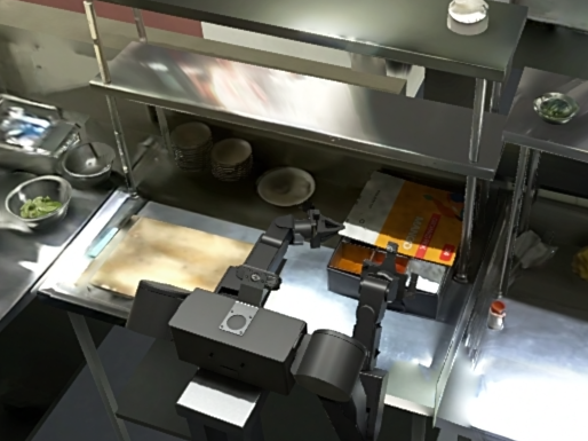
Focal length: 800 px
To fit around the steel bowl at (49, 184), the fingers should spread 0.20 m.
